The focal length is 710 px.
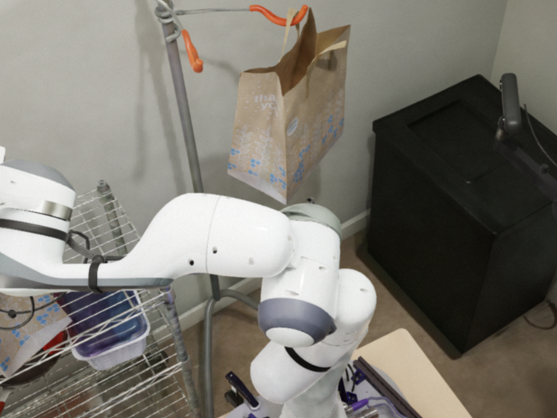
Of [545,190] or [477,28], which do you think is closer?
[545,190]

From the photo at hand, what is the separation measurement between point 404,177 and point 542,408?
3.025 feet

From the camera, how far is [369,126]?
2585 mm

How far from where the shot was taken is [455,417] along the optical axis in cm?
161.4

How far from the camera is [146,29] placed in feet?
5.817

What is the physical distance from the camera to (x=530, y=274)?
2417 mm

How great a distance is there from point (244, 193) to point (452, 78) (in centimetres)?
95.8

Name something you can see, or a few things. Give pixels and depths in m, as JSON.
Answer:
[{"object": "brown paper bag", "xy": [265, 153], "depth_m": 1.675}, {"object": "grey metal stand", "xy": [160, 11], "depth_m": 1.585}, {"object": "white plastic basket", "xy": [121, 350], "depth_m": 1.764}]

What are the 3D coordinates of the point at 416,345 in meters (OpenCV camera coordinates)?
(0.341, 0.338, 1.744)

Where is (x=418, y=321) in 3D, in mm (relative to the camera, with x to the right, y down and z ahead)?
(530, 425, 2658)

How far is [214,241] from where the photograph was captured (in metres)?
0.935

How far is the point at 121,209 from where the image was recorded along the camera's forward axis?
5.941 feet

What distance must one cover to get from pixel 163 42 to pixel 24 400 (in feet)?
4.418

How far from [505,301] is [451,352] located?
0.927 ft

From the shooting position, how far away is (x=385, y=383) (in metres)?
1.646

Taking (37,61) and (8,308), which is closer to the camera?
(8,308)

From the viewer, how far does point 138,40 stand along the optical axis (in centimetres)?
178.1

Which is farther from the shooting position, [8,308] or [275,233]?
[8,308]
